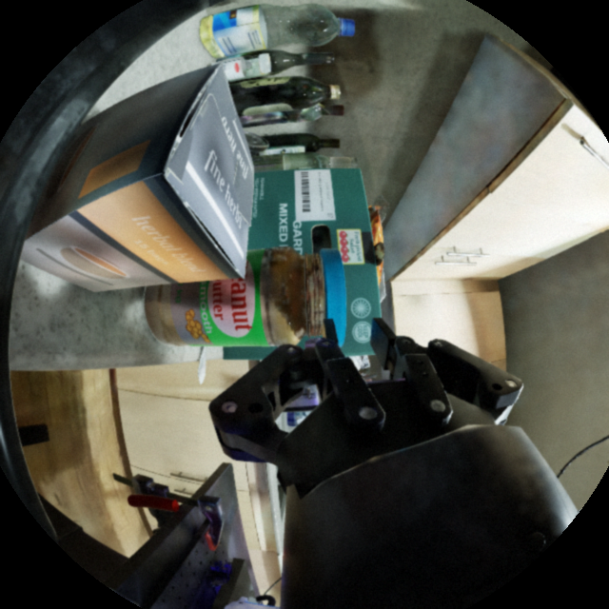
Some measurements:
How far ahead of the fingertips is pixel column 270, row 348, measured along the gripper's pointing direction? 0.215m
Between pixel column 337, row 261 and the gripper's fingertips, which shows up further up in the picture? pixel column 337, row 261
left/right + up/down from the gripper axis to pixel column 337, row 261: 0.008m to the left; 0.045m up
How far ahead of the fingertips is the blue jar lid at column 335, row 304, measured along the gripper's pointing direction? 0.017m
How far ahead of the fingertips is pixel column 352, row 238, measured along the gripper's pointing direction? 0.309m
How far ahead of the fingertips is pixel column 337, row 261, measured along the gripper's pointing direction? 0.037m
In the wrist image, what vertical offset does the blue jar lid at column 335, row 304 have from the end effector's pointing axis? 0.015m up
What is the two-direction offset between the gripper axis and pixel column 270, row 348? 0.098m to the left; 0.134m down
